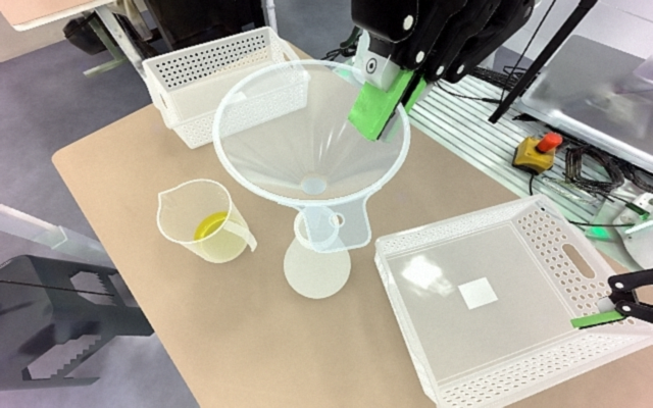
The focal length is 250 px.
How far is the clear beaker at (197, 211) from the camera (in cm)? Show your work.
Real size: about 12.9 cm
Edges: (186, 182), (218, 263)
Size in the image = sqrt((218 - 186)^2 + (263 - 182)^2) = 87 px
Distance from the camera = focal length * real size / size in the image = 250 * 12.9 / 87 = 37.1 cm
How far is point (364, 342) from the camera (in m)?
0.35
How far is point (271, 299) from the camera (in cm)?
37.5
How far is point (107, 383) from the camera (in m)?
1.03
